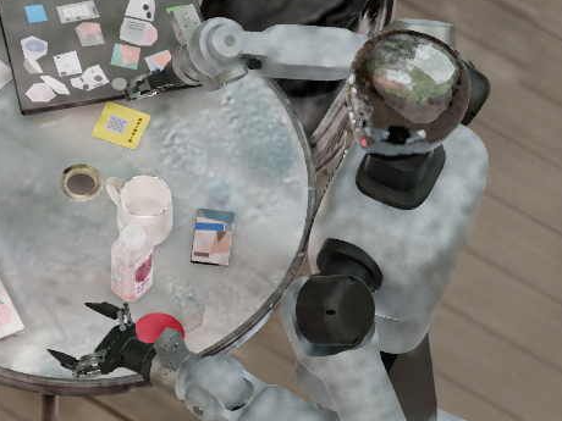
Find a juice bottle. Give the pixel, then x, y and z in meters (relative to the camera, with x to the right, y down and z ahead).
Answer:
[126, 282], at (-0.254, 0.119, 4.561)

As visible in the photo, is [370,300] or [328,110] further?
[328,110]

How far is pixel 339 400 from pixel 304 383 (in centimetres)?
36.2

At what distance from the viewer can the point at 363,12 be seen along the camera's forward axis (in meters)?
4.983

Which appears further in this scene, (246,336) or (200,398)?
(246,336)

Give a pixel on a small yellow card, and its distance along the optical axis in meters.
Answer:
[114, 125], 4.802 meters

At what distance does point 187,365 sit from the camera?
422.8cm

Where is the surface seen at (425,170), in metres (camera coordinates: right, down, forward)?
(0.209, -0.058, 3.995)

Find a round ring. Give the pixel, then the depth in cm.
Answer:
(83,198), 471.6 cm

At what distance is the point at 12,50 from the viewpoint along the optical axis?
15.886 feet

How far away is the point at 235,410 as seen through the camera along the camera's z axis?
4.171 meters

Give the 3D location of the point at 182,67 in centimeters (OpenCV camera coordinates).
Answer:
(-15.9, -23.1, 448.3)

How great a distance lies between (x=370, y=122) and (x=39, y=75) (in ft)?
3.672

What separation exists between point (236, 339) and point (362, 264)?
653 mm

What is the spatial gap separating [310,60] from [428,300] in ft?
1.702

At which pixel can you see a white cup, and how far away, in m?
(143, 205), 4.707 m

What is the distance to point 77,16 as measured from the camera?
4888 mm

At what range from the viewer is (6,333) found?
453.9cm

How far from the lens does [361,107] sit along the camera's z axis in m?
3.839

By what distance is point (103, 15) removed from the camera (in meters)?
4.893

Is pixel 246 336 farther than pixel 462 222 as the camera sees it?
Yes
